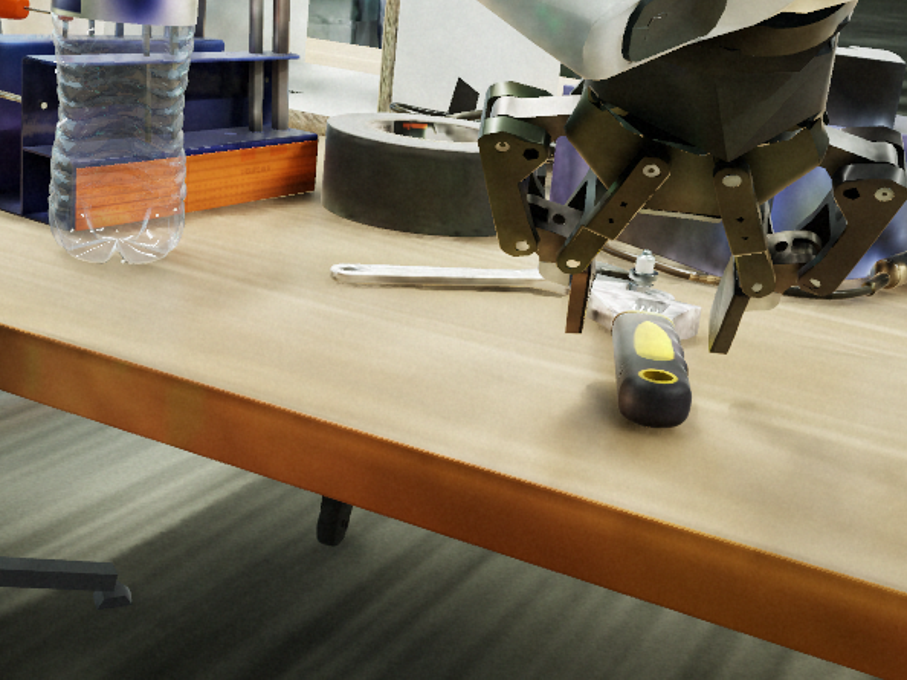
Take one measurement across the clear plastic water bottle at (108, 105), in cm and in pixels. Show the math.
True span ≈ 5.5 cm
Edges: (59, 105), (184, 106)
Span in pixels = √((184 − 59)² + (106 − 105)²) = 125 px
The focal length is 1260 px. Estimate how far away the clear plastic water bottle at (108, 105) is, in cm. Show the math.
Distance = focal length × true span ÷ span in pixels = 1260 × 5.5 ÷ 125 = 55.4 cm
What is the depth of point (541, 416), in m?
0.451
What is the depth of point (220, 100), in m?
0.745
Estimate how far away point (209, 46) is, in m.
0.787
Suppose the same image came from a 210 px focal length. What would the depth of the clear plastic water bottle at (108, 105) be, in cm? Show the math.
Distance = focal length × true span ÷ span in pixels = 210 × 5.5 ÷ 125 = 9.2 cm
